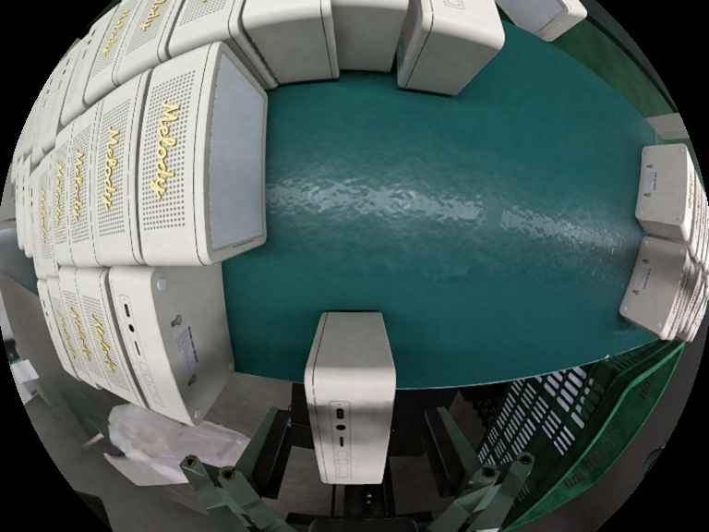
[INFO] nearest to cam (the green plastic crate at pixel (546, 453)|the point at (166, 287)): the point at (166, 287)
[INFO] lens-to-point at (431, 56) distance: 0.12 m
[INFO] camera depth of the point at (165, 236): 0.11 m
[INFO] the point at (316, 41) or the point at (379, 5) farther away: the point at (316, 41)
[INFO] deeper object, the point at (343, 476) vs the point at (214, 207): the point at (343, 476)
